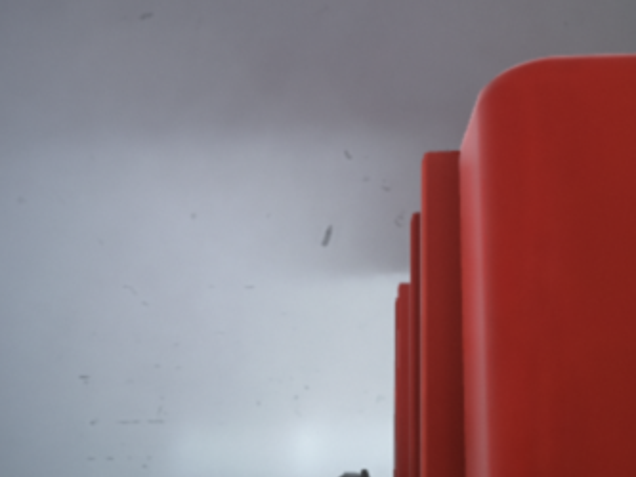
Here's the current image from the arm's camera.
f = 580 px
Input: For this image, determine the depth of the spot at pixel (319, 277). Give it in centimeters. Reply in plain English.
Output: The estimated depth of the spot at pixel (319, 277) from the camera is 22.7 centimeters.
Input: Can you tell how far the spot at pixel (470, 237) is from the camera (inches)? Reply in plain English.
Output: Looking through the camera, the spot at pixel (470, 237) is about 1.7 inches away.
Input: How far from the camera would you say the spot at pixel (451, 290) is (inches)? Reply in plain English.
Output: The estimated depth of the spot at pixel (451, 290) from the camera is 1.9 inches.
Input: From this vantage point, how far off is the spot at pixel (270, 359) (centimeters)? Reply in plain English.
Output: From the viewpoint of this photo, the spot at pixel (270, 359) is 23.4 centimeters away.
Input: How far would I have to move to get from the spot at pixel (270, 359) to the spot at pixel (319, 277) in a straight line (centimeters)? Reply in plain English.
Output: The real-world distance between the spot at pixel (270, 359) and the spot at pixel (319, 277) is approximately 3.9 centimeters.
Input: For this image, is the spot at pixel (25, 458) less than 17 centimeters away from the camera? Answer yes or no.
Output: no
